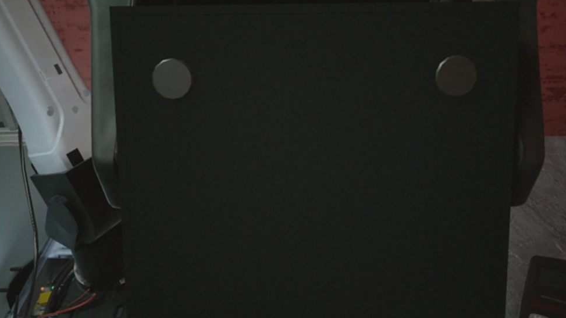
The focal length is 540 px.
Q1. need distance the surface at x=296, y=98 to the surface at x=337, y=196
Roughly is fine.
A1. About 2 centimeters.

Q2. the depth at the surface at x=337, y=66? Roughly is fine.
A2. About 9 centimeters.

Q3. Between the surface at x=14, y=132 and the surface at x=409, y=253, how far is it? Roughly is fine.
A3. About 83 centimeters.

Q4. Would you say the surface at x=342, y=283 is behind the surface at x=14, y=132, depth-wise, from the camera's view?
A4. No.

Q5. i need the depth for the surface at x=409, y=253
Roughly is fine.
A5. About 9 centimeters.

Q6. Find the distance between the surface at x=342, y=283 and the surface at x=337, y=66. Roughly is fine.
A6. About 4 centimeters.

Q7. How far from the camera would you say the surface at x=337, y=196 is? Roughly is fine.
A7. About 9 centimeters.

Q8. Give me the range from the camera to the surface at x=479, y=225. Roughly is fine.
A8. About 9 centimeters.

